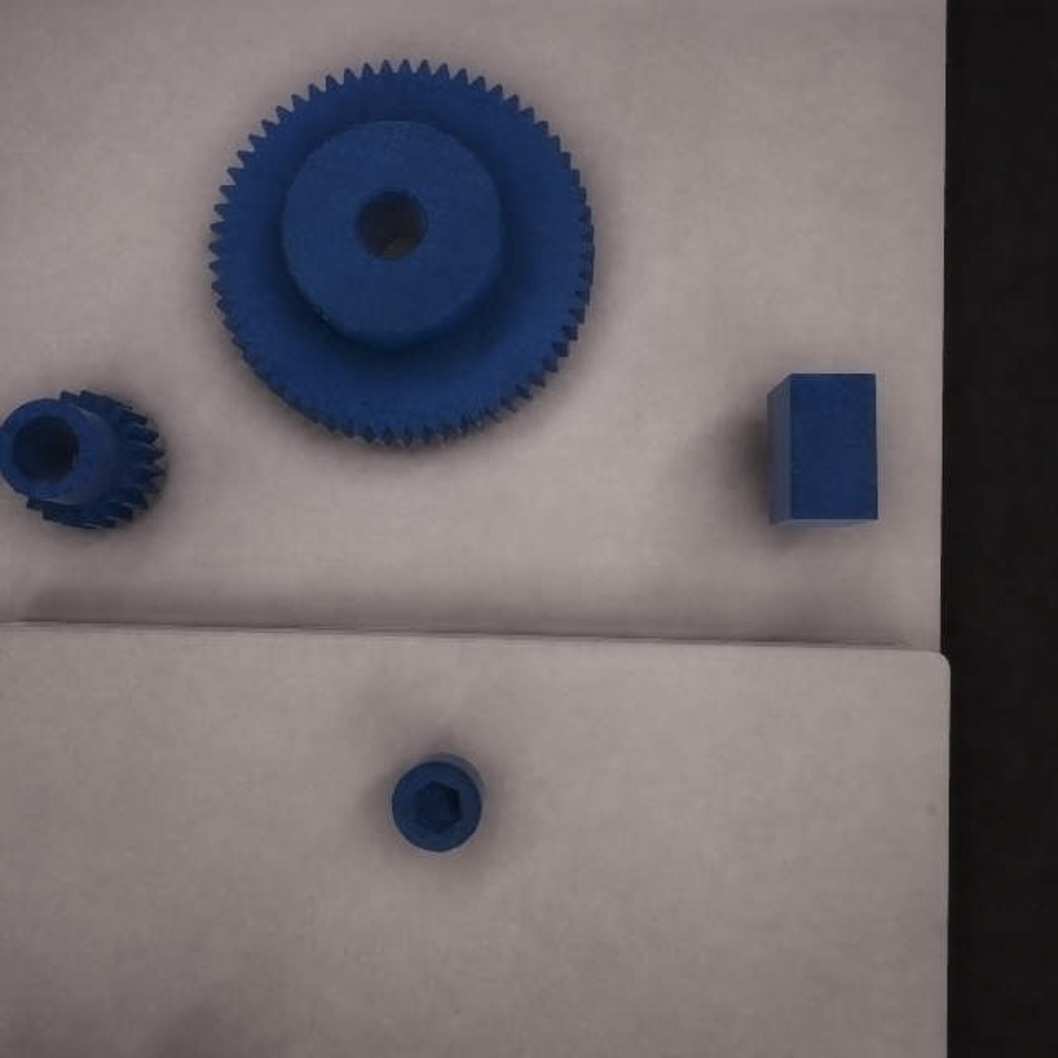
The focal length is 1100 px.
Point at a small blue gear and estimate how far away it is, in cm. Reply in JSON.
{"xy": [116, 481], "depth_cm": 17.6}
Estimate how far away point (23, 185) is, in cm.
19.0
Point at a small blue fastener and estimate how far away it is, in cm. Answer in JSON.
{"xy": [427, 791], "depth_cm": 15.8}
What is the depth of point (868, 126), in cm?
18.5
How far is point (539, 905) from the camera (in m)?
0.166
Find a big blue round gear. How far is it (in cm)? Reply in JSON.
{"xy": [455, 369], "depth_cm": 17.5}
